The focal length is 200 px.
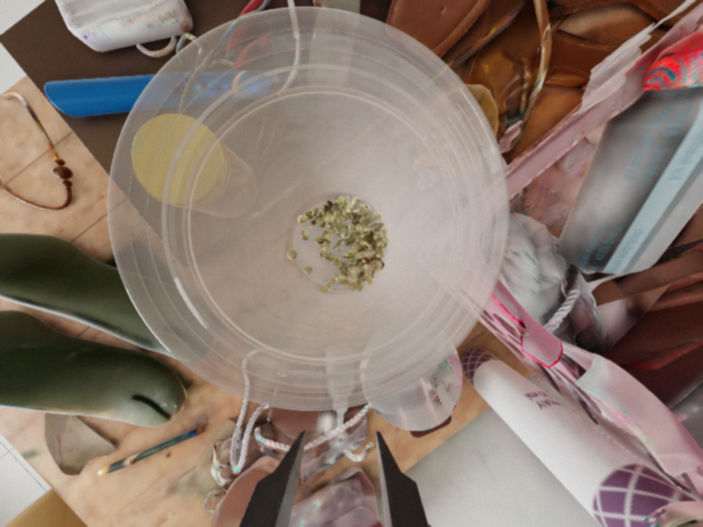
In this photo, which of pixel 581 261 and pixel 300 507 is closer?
pixel 581 261

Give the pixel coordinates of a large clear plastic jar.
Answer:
[173,180]

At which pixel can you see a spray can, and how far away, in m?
(579, 446), 0.137 m

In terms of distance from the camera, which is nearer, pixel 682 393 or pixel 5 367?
pixel 682 393

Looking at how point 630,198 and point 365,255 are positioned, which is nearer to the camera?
point 630,198

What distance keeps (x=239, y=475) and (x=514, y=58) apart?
1.975ft

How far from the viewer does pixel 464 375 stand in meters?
0.257

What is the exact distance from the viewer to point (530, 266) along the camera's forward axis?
0.164 meters

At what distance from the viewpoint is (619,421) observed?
134 millimetres

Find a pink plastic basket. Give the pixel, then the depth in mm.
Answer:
(672,444), 96 mm

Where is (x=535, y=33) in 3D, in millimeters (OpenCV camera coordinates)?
(218, -272, 240)

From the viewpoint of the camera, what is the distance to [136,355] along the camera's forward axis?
0.238m

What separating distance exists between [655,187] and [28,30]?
51.4 centimetres

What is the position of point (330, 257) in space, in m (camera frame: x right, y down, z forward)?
(-0.024, -0.007, 0.238)

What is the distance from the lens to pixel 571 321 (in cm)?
16.8

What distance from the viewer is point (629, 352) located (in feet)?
0.600

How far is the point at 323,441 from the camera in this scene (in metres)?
0.214

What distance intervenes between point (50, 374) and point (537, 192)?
19.82 inches

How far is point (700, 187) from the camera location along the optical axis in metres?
0.108

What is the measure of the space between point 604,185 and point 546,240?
4.9 centimetres
